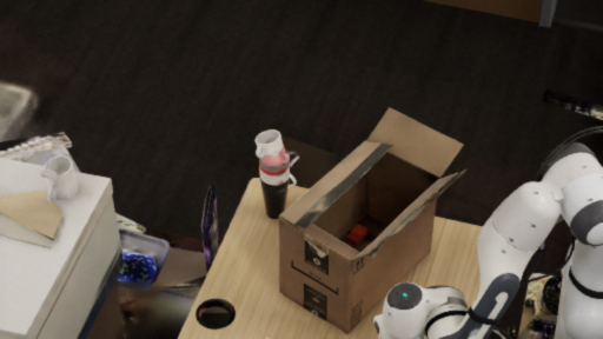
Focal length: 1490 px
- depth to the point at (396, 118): 3.57 meters.
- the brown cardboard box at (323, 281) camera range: 3.43 meters.
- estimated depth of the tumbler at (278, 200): 3.69 meters.
